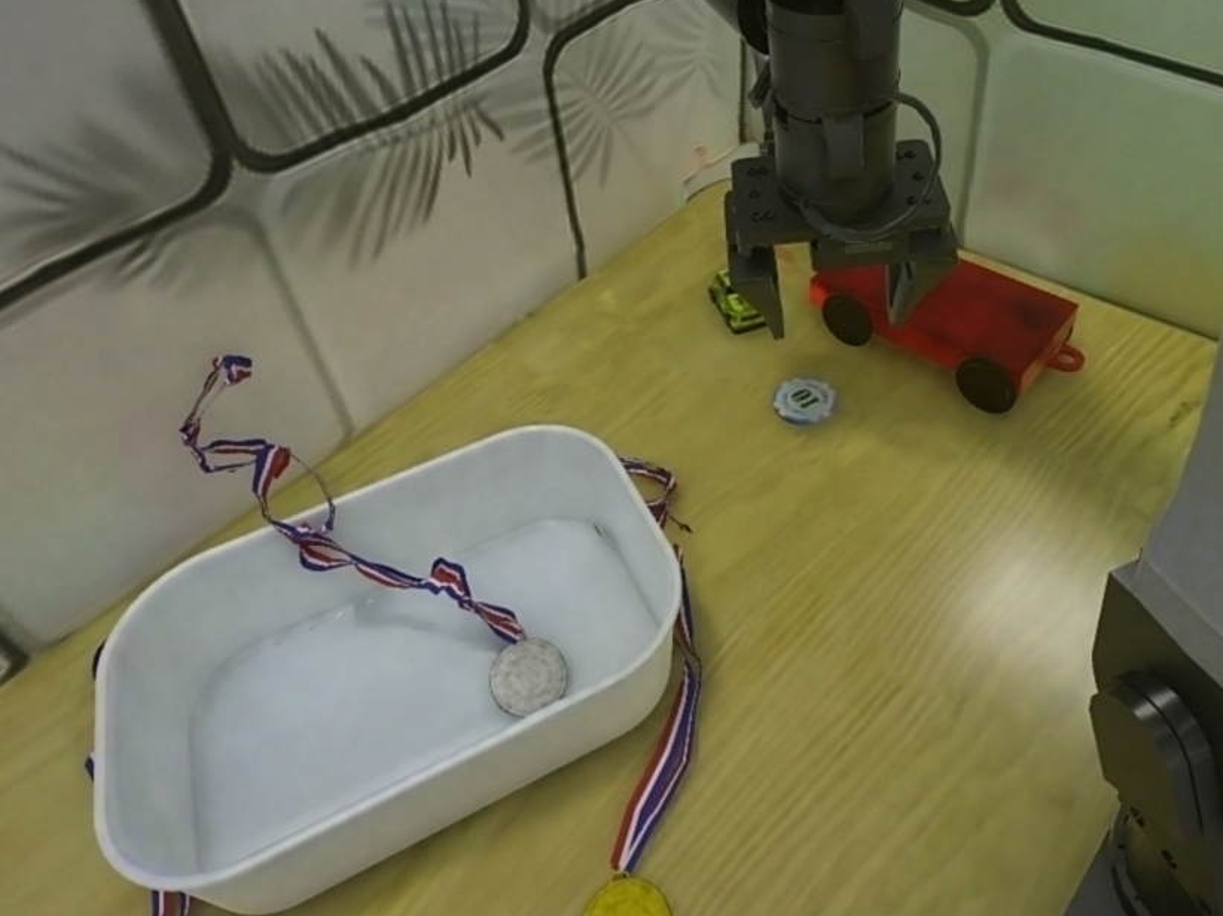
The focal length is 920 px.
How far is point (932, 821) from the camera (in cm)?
38.1
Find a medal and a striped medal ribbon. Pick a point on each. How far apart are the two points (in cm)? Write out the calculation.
Medal: pixel (522, 671), depth ≈ 43.7 cm
Striped medal ribbon: pixel (683, 715), depth ≈ 42.2 cm
Offset in the image plane ≈ 7.8 cm
Depth offset = 43.7 - 42.2 = 1.5 cm
Straight-line distance = sqrt(offset in the image plane^2 + depth offset^2) = sqrt(7.8^2 + 1.5^2) = 7.9 cm
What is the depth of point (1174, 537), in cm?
24.3
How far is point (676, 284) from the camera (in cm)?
67.9
